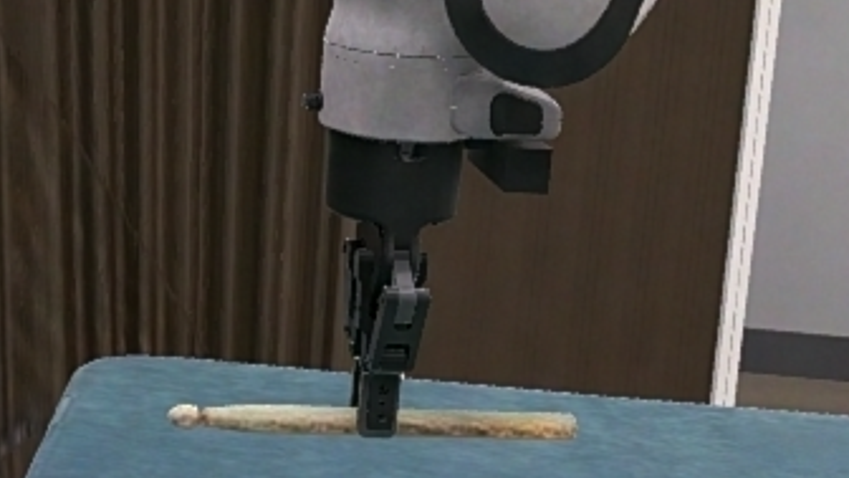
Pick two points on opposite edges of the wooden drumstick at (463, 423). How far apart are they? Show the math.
True span ≈ 10.5 cm
Edge pixels: (396, 422), (575, 427)
Apparent span = sqrt((575 - 396)^2 + (427 - 422)^2) = 179 px
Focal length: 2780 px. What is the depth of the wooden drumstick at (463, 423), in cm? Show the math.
Depth = focal length * true span / apparent span = 2780 * 10.5 / 179 = 163.1 cm
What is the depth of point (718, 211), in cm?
268.8
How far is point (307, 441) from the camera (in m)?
1.777
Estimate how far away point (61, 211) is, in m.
2.010
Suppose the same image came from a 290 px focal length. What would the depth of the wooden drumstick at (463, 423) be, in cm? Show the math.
Depth = focal length * true span / apparent span = 290 * 10.5 / 179 = 17.0 cm
